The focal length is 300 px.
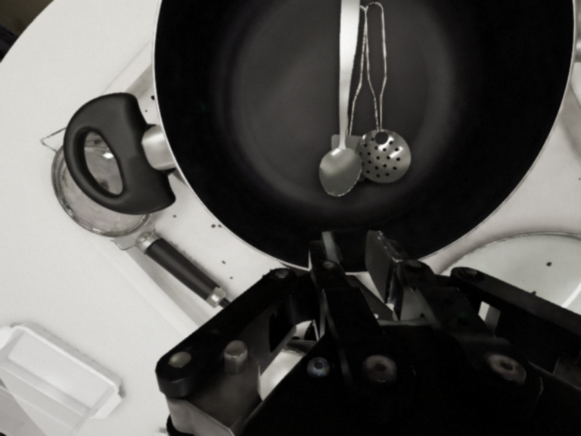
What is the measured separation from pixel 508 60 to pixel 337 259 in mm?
206

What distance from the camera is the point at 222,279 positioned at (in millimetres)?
352

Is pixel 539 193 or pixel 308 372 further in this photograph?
pixel 539 193

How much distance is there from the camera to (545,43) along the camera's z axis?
17.8 centimetres

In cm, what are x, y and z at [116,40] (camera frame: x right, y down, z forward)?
(-16.2, -16.5, 27.7)

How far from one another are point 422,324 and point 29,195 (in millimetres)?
422

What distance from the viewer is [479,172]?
0.751 ft

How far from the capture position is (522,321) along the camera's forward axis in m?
0.093

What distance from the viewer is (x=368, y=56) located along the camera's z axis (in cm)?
26.0

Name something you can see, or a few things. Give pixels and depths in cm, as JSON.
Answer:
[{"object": "plastic butter dish", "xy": [45, 337], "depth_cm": 39.5}, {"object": "perforated metal utensil", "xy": [401, 144], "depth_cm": 28.1}, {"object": "steel spoon", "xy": [338, 174], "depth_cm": 28.0}, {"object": "small steel turner", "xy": [352, 143], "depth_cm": 28.4}]

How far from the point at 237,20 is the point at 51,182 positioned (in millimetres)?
242

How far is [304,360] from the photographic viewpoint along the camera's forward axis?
0.078 metres

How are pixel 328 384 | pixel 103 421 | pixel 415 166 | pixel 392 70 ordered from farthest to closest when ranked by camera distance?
1. pixel 103 421
2. pixel 415 166
3. pixel 392 70
4. pixel 328 384

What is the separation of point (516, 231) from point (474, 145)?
4.94 inches

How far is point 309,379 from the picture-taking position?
7.0 cm

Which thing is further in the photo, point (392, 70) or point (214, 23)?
point (392, 70)

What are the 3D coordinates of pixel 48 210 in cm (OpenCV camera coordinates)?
(-27.8, -0.9, 34.2)

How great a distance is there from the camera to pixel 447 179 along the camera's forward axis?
262mm
